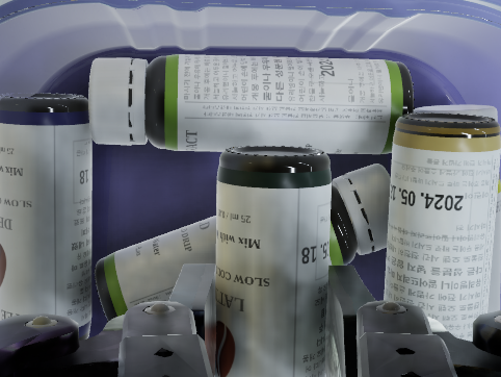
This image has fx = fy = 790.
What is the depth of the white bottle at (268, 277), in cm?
16.1
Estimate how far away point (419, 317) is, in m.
0.13
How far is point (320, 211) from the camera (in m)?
0.16
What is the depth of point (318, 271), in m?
0.16
